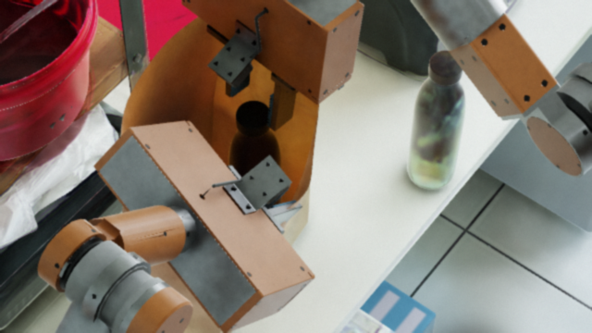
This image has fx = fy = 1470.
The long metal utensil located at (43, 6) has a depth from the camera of 4.3 ft.
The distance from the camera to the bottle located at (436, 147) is 4.7 ft.
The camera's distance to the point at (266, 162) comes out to 3.6 ft.
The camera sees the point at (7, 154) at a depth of 4.4 ft.
